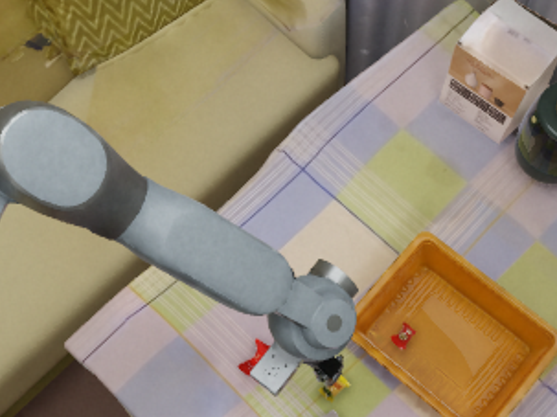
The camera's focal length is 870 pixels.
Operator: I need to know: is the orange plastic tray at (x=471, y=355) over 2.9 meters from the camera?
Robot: No.
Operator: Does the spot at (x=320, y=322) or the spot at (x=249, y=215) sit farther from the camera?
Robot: The spot at (x=249, y=215).
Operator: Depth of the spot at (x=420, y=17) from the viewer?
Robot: 1.79 meters.
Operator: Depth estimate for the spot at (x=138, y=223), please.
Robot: 0.82 meters.
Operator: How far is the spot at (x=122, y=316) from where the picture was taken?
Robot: 1.34 meters.
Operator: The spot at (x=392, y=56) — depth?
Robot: 1.50 meters.
